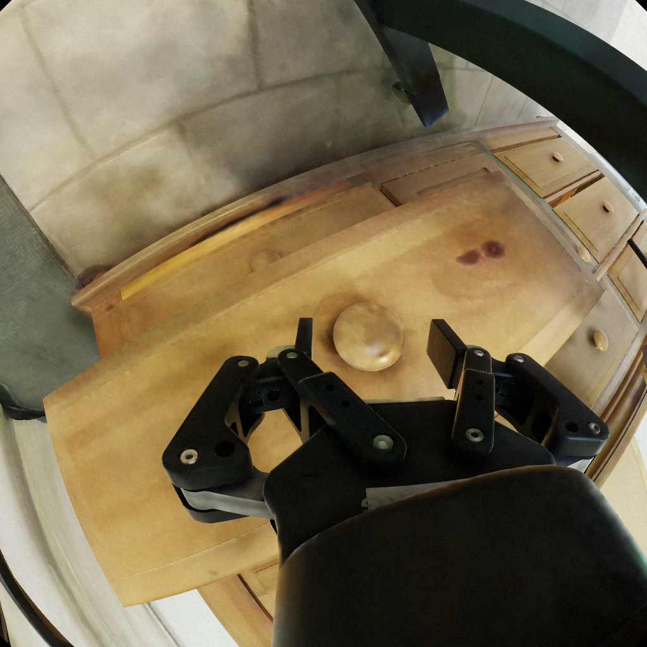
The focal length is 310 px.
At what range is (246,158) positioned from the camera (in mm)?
541

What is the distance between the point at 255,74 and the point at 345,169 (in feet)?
0.93

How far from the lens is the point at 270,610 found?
1.012 ft

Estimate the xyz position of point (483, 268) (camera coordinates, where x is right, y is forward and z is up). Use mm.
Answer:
(132, 231, 45)

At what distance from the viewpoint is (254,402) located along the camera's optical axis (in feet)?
0.39

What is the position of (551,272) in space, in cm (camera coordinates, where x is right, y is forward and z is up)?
(21.4, 23.3, 4.8)

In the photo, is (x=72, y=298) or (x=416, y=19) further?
(x=72, y=298)

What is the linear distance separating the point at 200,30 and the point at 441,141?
62.4cm

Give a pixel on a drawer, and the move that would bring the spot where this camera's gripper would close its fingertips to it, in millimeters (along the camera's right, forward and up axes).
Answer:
[603, 225], offset (771, 423, 284)

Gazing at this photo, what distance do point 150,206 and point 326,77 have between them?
1.376ft

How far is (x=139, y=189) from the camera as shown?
1.505 ft

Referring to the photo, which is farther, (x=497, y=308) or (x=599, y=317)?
(x=599, y=317)

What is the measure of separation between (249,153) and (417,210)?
1.410 feet

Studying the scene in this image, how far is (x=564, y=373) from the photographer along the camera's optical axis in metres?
0.44

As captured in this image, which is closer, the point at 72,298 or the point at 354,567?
the point at 354,567

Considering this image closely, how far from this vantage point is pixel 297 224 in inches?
20.04

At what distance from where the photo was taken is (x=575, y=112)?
0.544 feet

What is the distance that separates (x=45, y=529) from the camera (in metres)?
0.44
